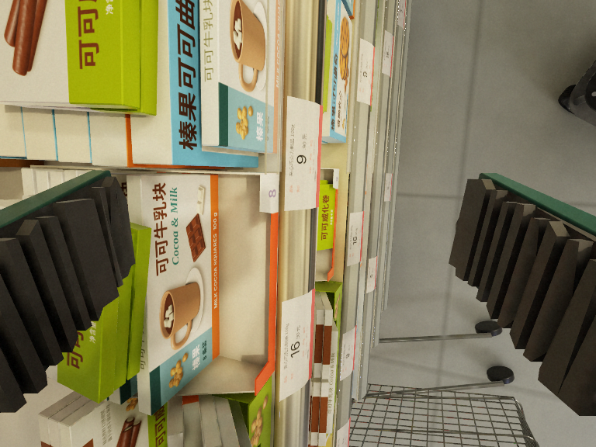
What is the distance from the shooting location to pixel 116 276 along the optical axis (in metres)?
0.071

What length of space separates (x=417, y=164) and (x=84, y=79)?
1.409 metres

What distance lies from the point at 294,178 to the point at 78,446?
244 mm

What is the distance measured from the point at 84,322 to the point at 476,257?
80 mm

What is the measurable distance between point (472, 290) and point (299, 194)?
1400 mm

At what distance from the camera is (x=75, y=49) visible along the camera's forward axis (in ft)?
0.504

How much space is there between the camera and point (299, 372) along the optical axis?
0.292 meters

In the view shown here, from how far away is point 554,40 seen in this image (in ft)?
3.909

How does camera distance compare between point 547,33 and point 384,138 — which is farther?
point 547,33

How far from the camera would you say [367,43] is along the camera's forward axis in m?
0.477

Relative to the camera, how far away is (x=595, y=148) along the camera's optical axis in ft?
3.921

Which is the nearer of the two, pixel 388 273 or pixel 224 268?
pixel 224 268

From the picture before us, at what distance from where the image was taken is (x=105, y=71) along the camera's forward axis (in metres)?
0.150

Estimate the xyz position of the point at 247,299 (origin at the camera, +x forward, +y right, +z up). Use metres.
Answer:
(0.278, -0.042, -0.065)

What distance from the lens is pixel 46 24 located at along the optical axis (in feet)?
0.517

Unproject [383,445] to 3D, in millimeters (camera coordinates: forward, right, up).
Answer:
(1650, 430, -1115)

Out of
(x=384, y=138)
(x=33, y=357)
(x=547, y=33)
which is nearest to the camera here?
(x=33, y=357)
